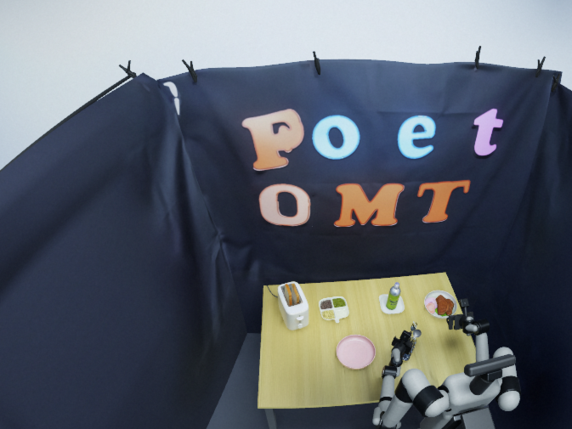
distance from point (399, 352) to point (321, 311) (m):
0.55
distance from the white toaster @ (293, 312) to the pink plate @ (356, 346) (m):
0.38
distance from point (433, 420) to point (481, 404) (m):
0.21
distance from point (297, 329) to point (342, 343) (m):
0.26
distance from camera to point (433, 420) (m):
1.06
